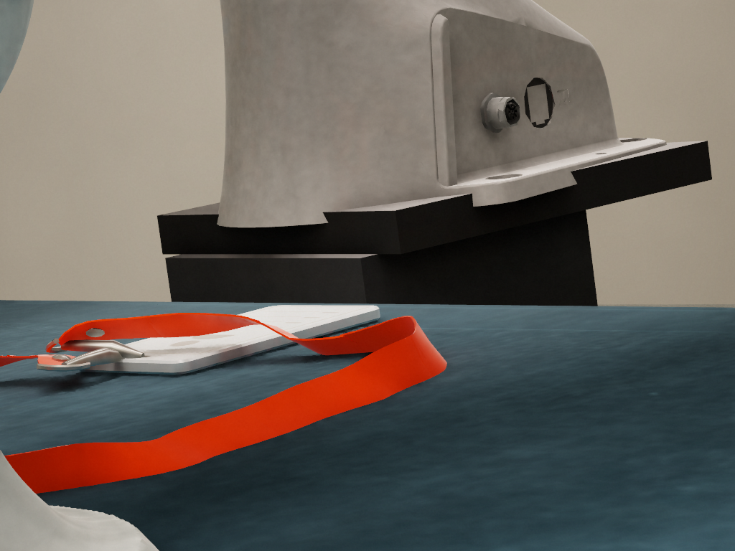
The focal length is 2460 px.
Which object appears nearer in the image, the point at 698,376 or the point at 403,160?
the point at 698,376

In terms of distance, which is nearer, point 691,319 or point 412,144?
point 691,319

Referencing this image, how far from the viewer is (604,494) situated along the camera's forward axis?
0.536 metres

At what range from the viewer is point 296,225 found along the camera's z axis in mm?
1094

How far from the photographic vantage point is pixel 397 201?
1075 mm

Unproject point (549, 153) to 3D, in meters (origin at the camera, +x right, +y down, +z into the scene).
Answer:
(0.084, -0.056, 1.140)

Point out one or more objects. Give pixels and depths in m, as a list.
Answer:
- orange lanyard (344, 391): 0.687 m

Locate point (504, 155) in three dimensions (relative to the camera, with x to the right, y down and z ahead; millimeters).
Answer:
(62, -54, 1113)

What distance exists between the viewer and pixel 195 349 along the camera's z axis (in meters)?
0.800

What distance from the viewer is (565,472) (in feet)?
1.849

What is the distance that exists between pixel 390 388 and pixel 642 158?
18.50 inches

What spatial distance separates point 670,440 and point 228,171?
0.563 metres

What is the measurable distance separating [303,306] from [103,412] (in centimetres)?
14.8

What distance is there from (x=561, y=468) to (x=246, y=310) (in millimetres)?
361

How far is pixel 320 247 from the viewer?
1.084 metres

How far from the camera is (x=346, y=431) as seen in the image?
2.131ft

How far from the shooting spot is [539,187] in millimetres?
1091
